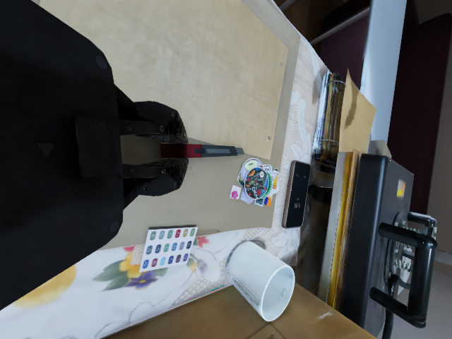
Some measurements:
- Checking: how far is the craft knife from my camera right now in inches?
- 7.3 in
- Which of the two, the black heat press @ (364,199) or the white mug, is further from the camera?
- The black heat press
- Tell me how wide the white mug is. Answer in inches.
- 3.1 in
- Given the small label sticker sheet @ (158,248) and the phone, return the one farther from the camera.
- The phone
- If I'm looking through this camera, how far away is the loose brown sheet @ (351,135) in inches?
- 18.6 in
